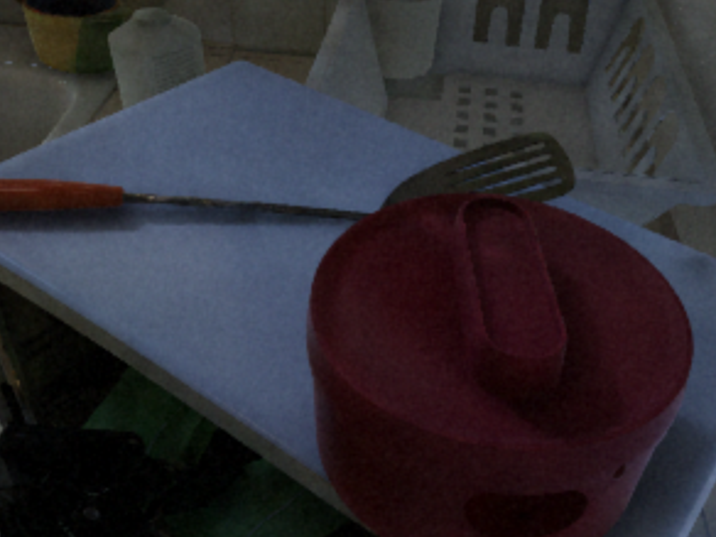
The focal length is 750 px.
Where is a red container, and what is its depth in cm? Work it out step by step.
Location: (447, 371)
Endpoints: (311, 293), (646, 460)
Span in pixels = √((646 − 311)² + (460 − 293)²) = 374 px
Real span ≈ 11.0 cm
Depth = focal length × real span ÷ span in pixels = 750 × 11.0 ÷ 374 = 22.1 cm
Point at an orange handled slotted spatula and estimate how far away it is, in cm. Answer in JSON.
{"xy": [50, 199], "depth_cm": 33.6}
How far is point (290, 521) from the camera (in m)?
0.319
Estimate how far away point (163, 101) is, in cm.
42.7
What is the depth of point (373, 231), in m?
0.257
